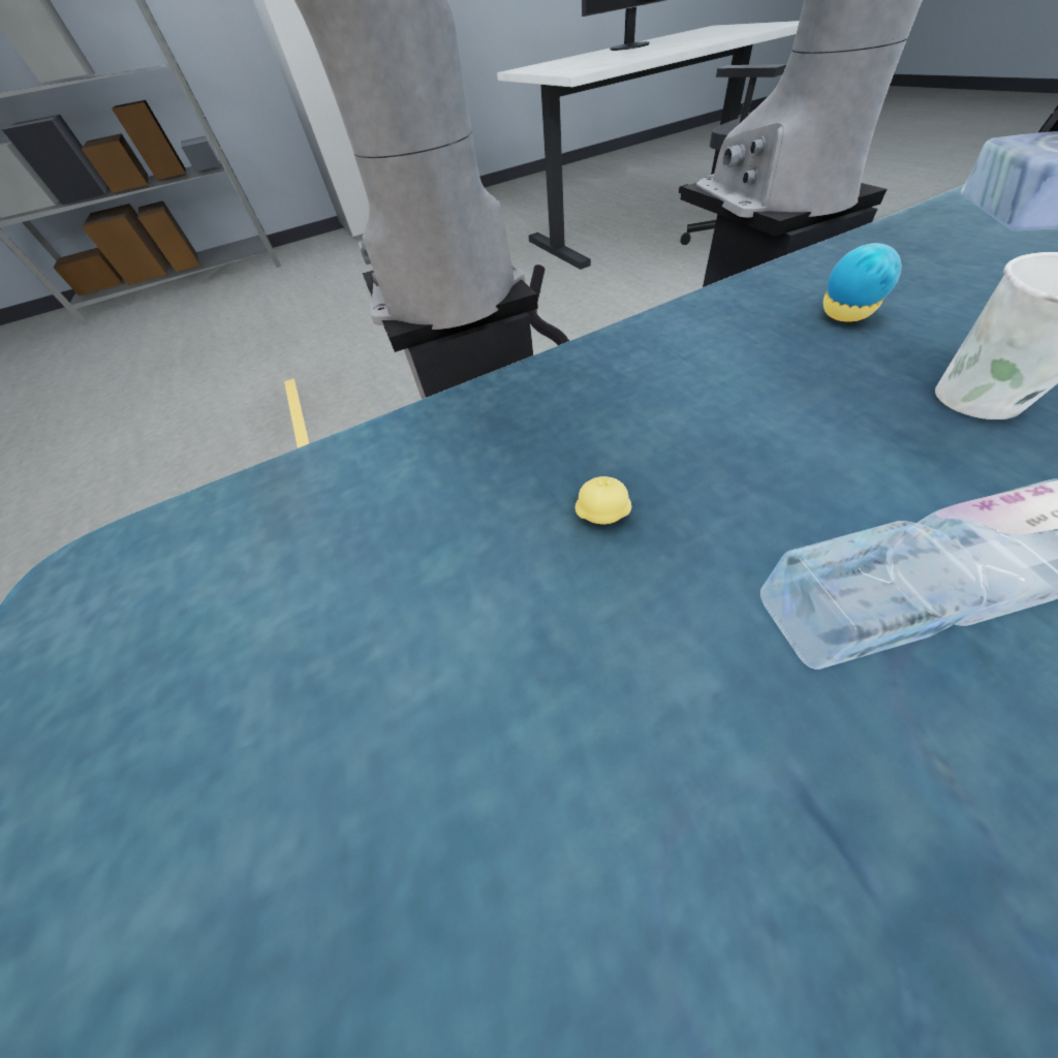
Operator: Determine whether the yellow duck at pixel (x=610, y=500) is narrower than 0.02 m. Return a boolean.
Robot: False
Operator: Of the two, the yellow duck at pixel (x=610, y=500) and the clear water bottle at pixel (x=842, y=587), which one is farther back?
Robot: The yellow duck.
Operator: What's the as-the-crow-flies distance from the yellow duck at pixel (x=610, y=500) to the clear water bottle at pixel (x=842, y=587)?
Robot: 0.122 m.
